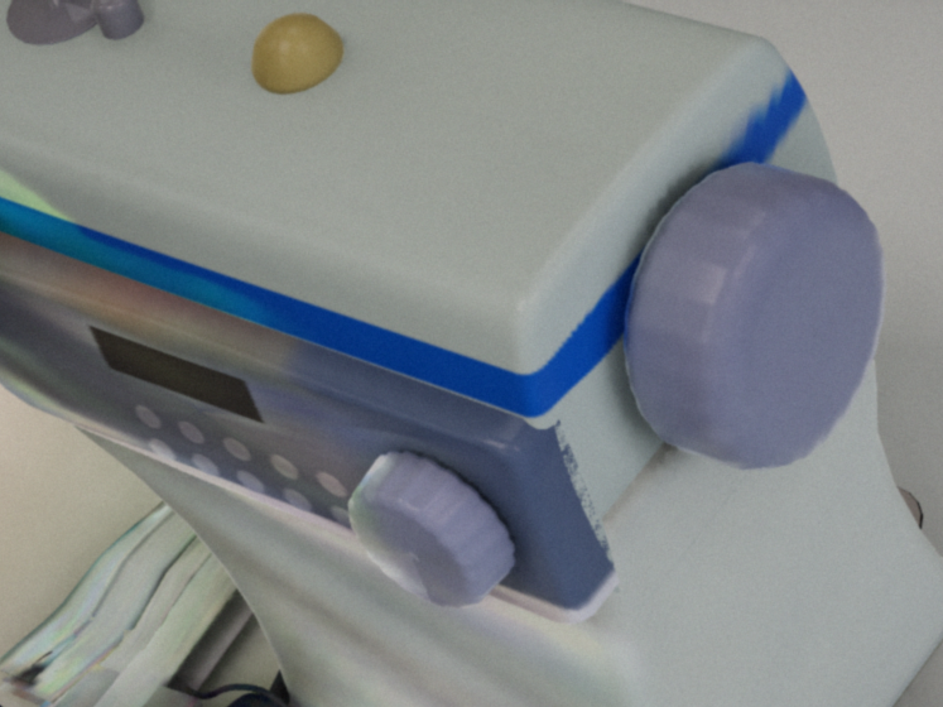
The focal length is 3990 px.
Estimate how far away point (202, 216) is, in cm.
97.3
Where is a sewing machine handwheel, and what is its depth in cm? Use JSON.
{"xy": [806, 279], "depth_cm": 93.6}
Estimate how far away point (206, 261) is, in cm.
97.8
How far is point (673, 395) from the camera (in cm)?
93.2
